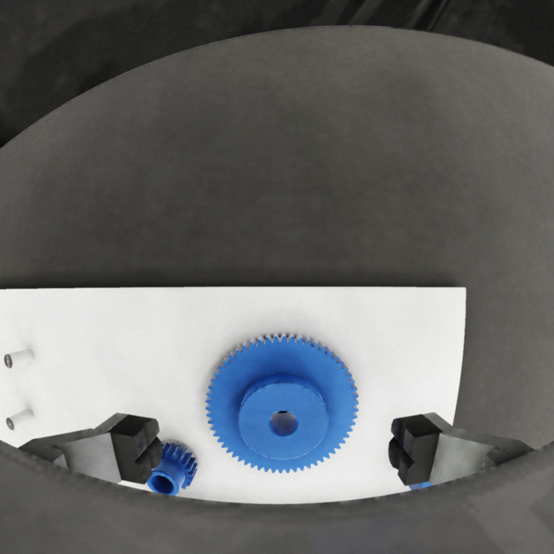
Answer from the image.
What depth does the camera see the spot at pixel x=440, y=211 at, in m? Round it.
~0.13 meters
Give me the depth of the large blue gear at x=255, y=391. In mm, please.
~95 millimeters
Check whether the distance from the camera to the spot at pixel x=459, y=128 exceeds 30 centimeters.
no
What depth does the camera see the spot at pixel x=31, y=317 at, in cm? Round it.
~12 centimeters
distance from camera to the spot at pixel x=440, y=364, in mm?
~116 millimeters
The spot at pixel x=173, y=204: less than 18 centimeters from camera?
yes
